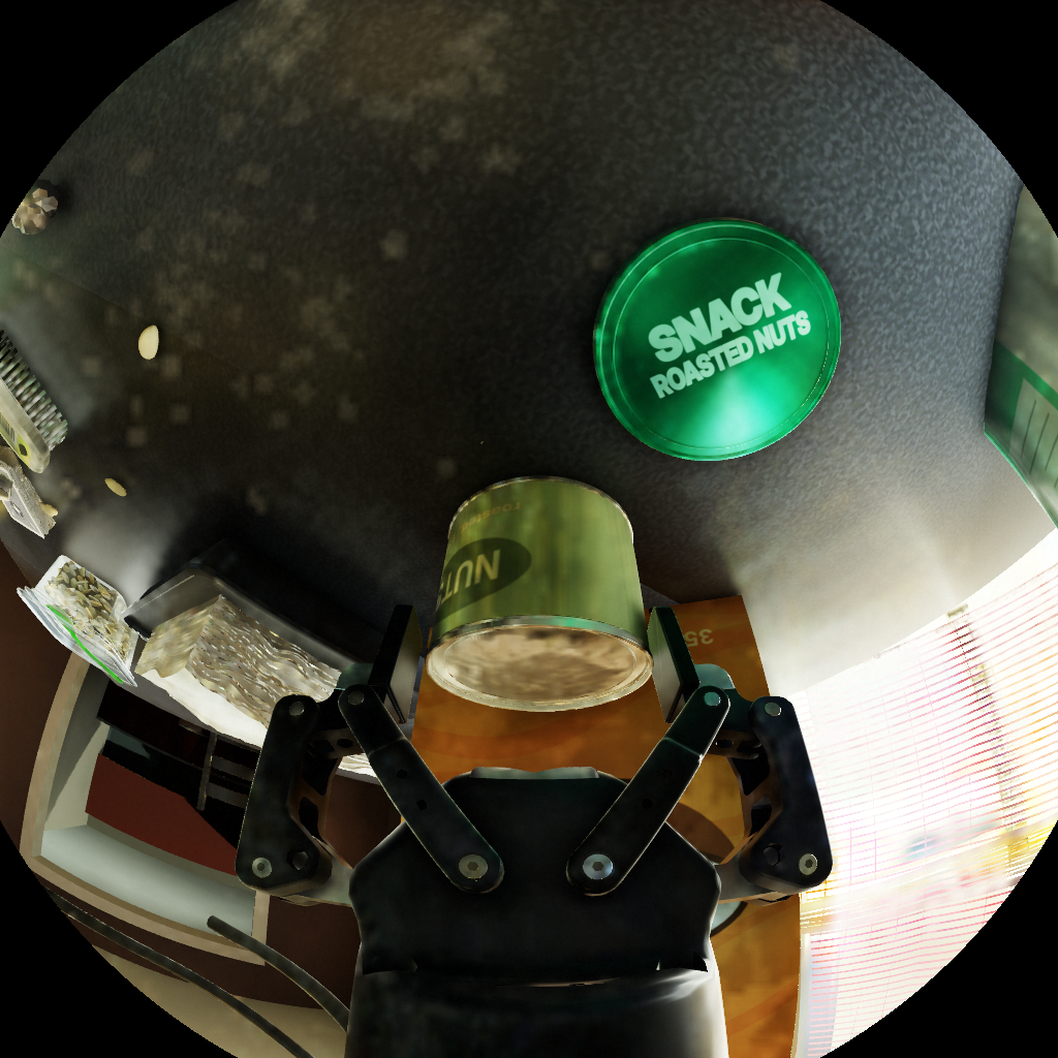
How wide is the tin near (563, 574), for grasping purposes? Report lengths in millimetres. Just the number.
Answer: 72
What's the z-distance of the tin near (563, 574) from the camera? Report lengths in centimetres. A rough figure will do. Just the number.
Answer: 13
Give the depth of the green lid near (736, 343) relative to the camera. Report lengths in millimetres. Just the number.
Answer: 109
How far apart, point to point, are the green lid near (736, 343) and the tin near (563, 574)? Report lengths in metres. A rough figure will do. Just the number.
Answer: 0.09
